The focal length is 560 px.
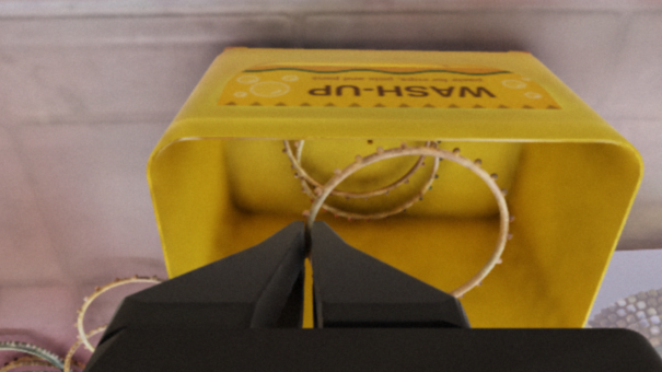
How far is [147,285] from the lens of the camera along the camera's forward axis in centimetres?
26.2

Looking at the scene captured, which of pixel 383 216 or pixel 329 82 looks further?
pixel 383 216

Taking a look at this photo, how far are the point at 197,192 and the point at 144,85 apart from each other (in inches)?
2.03

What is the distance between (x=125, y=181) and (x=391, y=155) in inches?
5.33

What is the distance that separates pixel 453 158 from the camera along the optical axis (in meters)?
0.137

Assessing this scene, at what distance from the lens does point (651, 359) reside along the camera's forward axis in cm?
6.5

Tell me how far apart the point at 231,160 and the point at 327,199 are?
0.042 meters

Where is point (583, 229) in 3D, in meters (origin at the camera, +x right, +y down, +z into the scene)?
(0.077, 0.013, 0.170)

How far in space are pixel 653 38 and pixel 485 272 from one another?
0.356 feet

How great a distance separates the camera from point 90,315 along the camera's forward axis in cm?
27.2

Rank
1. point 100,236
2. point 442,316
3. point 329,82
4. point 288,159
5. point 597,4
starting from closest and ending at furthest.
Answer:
point 442,316, point 329,82, point 597,4, point 288,159, point 100,236

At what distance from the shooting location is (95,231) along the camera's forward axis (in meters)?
0.243

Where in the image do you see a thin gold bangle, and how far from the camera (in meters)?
[323,193], 0.141 meters

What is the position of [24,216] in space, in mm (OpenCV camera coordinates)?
(-130, 13, 237)

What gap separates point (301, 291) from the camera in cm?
13.7

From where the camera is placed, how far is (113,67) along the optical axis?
0.657 feet

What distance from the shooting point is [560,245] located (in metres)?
0.185

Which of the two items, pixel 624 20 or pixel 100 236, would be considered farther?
pixel 100 236
